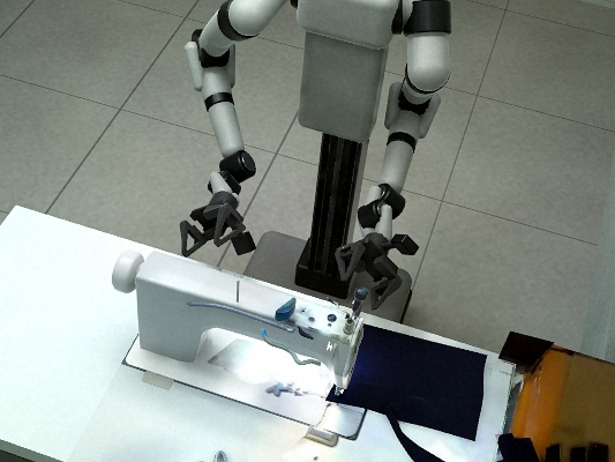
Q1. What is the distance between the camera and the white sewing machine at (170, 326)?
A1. About 1.86 m from the camera.

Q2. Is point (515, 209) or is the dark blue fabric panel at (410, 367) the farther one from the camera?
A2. Point (515, 209) sits farther back.

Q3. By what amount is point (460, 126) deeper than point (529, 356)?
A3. Point (460, 126) sits 1.61 m further back.

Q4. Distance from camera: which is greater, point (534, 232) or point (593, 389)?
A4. Farther: point (534, 232)

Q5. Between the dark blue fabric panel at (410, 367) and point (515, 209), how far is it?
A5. Best guess: 1.52 m.

